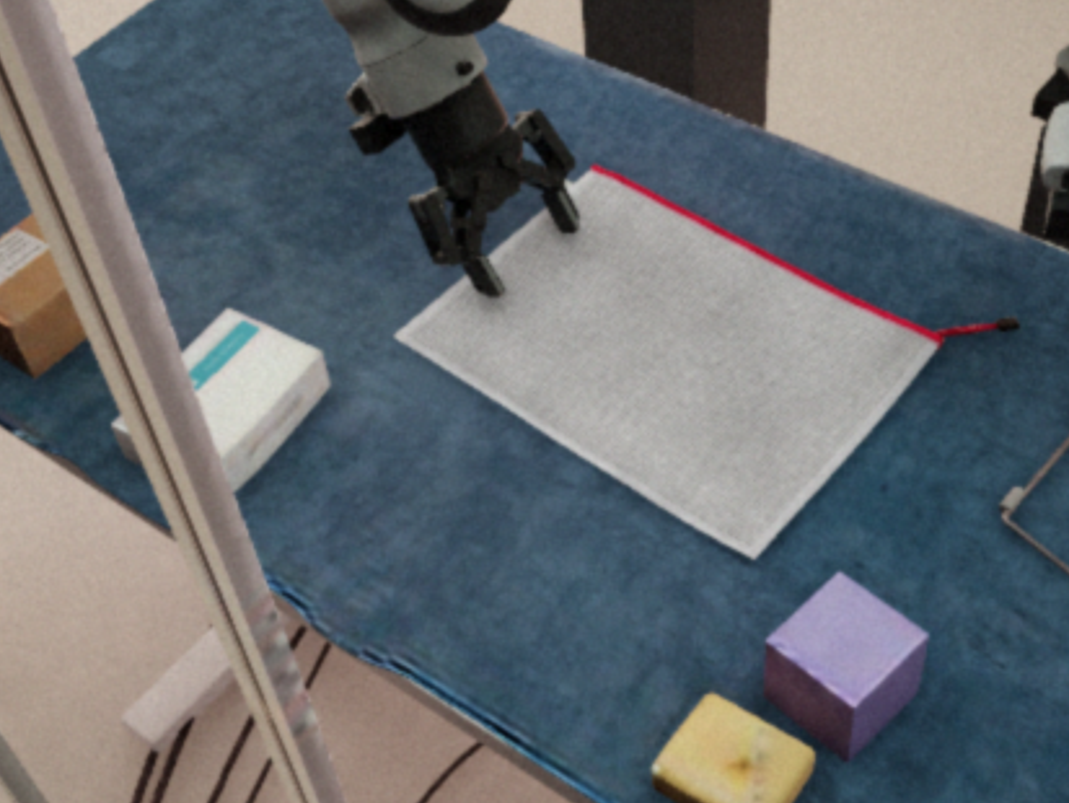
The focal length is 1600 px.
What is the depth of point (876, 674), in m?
0.972
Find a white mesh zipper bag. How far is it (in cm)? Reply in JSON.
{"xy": [731, 389], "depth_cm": 121.2}
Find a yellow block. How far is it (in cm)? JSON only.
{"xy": [720, 762], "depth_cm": 99.1}
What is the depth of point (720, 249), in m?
1.307
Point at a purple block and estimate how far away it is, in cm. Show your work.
Location: (878, 659)
Edge pixels: (797, 723), (890, 606)
Apparent span = √((890 - 797)² + (723 - 606)²) = 149 px
Real span ≈ 9.7 cm
Depth = focal length × real span / apparent span = 1600 × 9.7 / 149 = 104.2 cm
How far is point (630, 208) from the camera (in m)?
1.348
